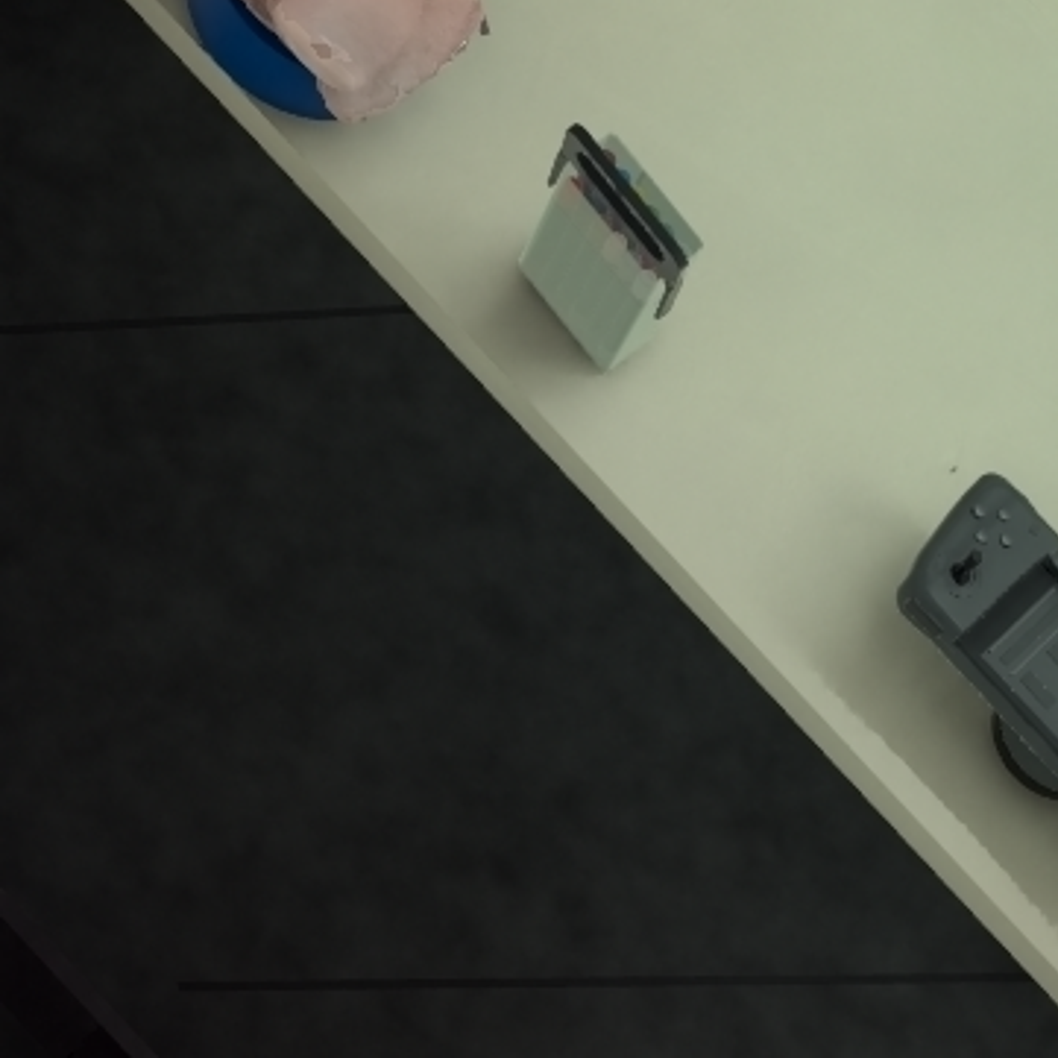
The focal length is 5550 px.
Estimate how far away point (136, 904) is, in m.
3.168
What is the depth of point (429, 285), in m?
2.532
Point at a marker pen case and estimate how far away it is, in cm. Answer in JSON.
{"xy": [611, 279], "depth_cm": 245.7}
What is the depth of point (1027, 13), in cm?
276.2
